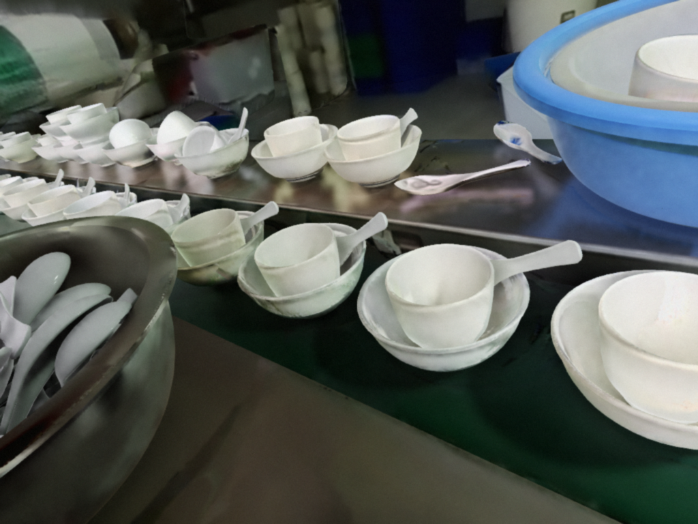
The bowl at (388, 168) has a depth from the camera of 44.8 cm.
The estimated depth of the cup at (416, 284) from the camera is 32.1 cm.
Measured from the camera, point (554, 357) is 28.5 cm away.
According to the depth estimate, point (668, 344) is 24.8 cm from the camera.
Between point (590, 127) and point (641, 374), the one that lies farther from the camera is point (590, 127).
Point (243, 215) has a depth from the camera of 49.1 cm.
